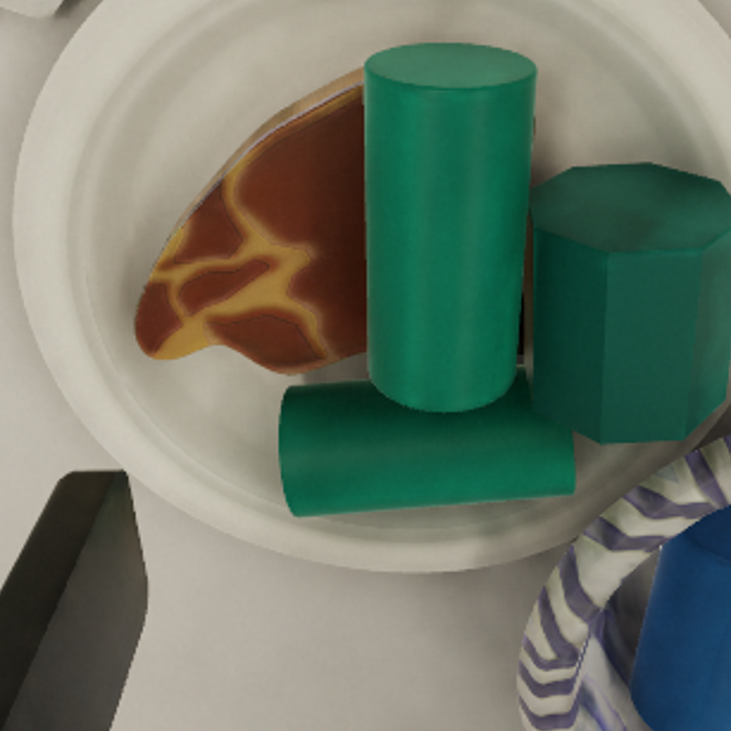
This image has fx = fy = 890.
the green cylinder at x=453, y=198 maximum length (centimetres):
6.4
estimated depth of the green eight sided block at x=610, y=365 (centimetres):
15.5
width of the green cylinder at x=453, y=198 (centimetres):
2.7
depth reading for the green cylinder at x=453, y=198 (centimetres):
14.0
distance the green cylinder at x=453, y=198 to the green eight sided block at x=610, y=365 (centimetres):
4.2
